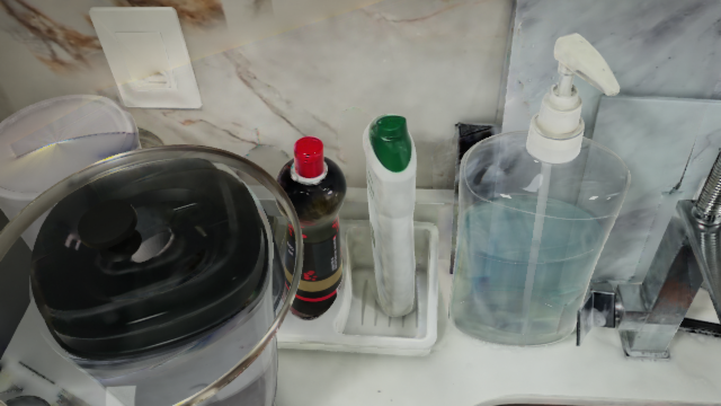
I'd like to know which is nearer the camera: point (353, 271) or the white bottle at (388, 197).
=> The white bottle at (388, 197) is closer.
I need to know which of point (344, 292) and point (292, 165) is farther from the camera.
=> Point (344, 292) is the more distant one.
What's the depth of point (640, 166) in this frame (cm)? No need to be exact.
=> I'd say 67 cm.
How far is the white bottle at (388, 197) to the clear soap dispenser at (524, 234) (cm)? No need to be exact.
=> approx 13 cm
